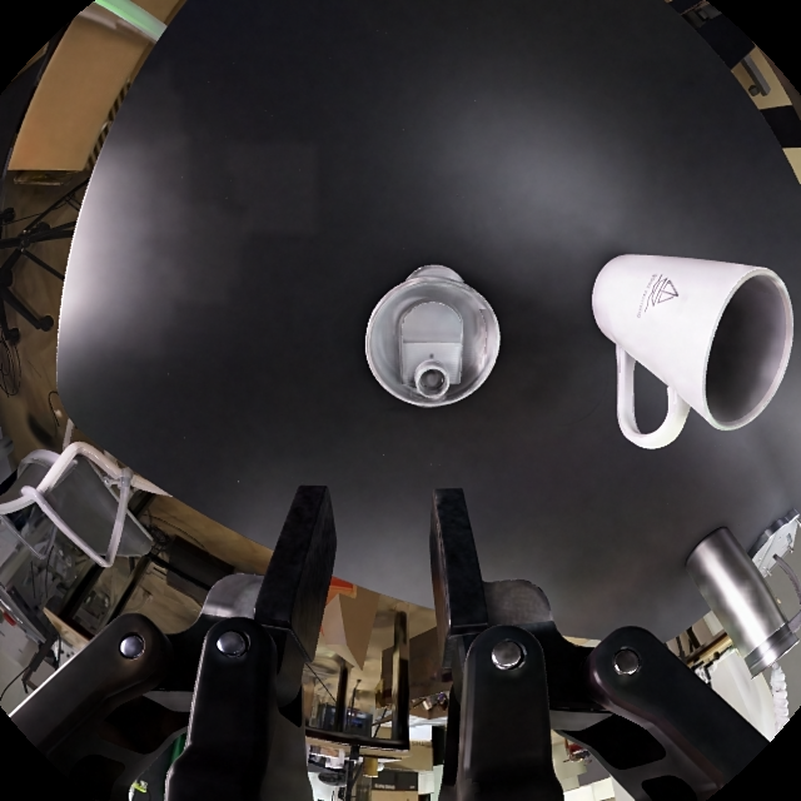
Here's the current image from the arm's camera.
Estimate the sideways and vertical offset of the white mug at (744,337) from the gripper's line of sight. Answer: right 21.2 centimeters and up 3.8 centimeters
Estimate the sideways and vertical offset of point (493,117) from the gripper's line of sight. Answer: right 6.5 centimeters and up 15.4 centimeters
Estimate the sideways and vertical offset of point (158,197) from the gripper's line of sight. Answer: left 17.8 centimeters and up 11.9 centimeters
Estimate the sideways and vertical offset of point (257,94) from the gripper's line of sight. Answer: left 9.3 centimeters and up 18.1 centimeters
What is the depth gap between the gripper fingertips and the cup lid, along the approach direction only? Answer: roughly 15.6 centimeters
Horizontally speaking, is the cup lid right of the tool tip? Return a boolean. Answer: true
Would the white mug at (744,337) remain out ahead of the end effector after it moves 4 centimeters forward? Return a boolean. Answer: true
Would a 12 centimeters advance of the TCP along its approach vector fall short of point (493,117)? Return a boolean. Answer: true
